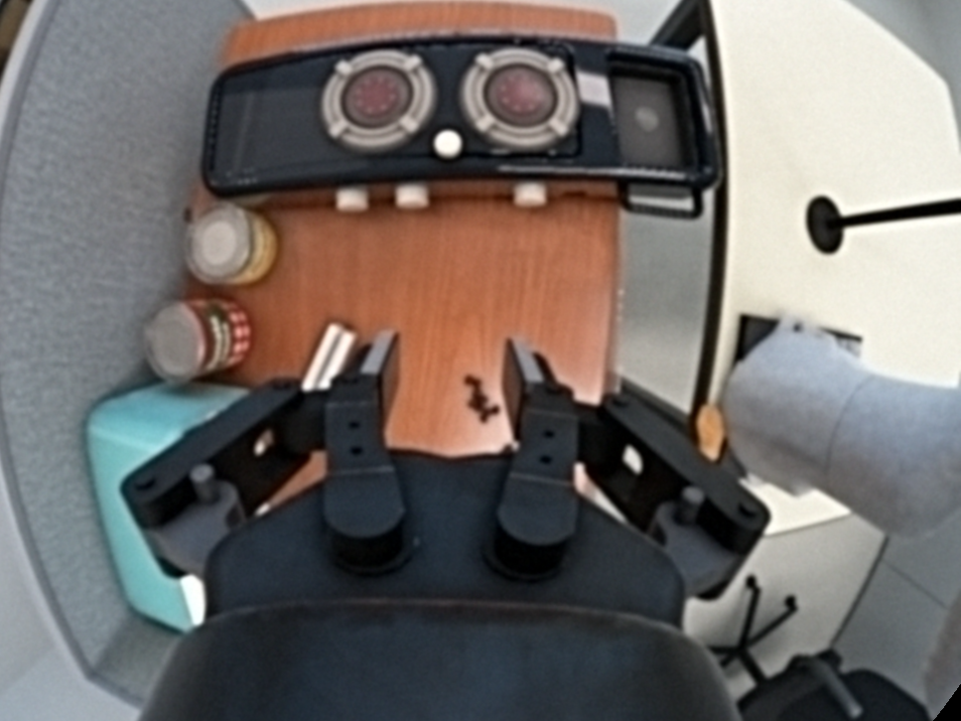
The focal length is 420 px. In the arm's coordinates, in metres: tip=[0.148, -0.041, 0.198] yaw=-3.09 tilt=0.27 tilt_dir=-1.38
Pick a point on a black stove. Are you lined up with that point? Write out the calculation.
Black stove: at (440, 97)
Spot straight below the gripper: (460, 322)
Error right in the picture ≈ -0.024 m
Error up in the picture ≈ 0.179 m
Picture right, in the arm's axes = (cos(yaw), sin(yaw)) = (cos(-3.09), sin(-3.09)) = (-0.999, -0.052)
Picture up, in the arm's axes = (-sin(yaw), cos(yaw)) = (0.052, -0.999)
Move = error right × picture right + error up × picture up = -0.024 × (-0.999, -0.052) + 0.179 × (0.052, -0.999) = (0.033, -0.178) m
Target = tip + move = (0.148, -0.041) + (0.033, -0.178) = (0.181, -0.219) m
Length of the move = √(0.033² + (-0.178)²) = 0.181 m
Lined up (within 0.02 m)? 0.181 ≥ 0.02, so no
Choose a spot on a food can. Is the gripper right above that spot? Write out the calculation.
Food can: at (170, 348)
Spot straight below the gripper: (460, 322)
Error right in the picture ≈ -0.239 m
Error up in the picture ≈ -0.026 m
Picture right, in the arm's axes = (cos(yaw), sin(yaw)) = (cos(-3.09), sin(-3.09)) = (-0.999, -0.052)
Picture up, in the arm's axes = (-sin(yaw), cos(yaw)) = (0.052, -0.999)
Move = error right × picture right + error up × picture up = -0.239 × (-0.999, -0.052) + (-0.026) × (0.052, -0.999) = (0.237, 0.038) m
Target = tip + move = (0.148, -0.041) + (0.237, 0.038) = (0.385, -0.003) m
Length of the move = √(0.237² + 0.038²) = 0.240 m
Lined up (within 0.02 m)? 0.240 ≥ 0.02, so no
